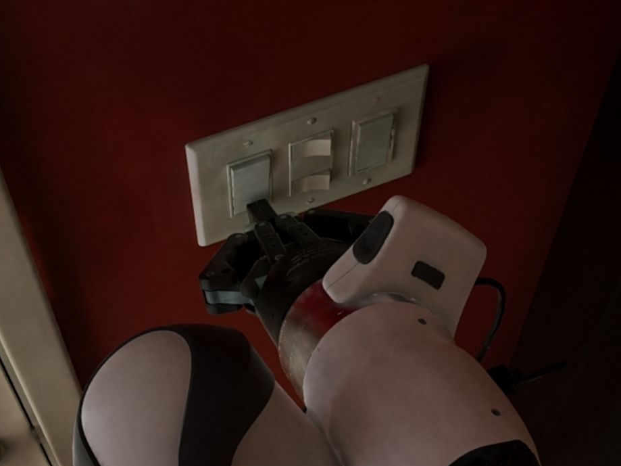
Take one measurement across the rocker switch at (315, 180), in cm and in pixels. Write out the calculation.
Physical size ≈ 2.7 cm
Endpoints: (292, 184), (329, 178)
Size in pixels = √((329 - 292)² + (184 - 178)²) = 37 px
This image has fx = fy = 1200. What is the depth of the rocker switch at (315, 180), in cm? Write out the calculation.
Depth = focal length × physical size / size in pixels = 1200 × 2.7 / 37 = 87.6 cm
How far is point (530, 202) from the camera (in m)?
1.029
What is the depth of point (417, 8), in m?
0.745
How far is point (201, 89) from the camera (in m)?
0.727
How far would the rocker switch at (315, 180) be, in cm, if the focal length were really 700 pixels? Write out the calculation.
Depth = focal length × physical size / size in pixels = 700 × 2.7 / 37 = 51.1 cm
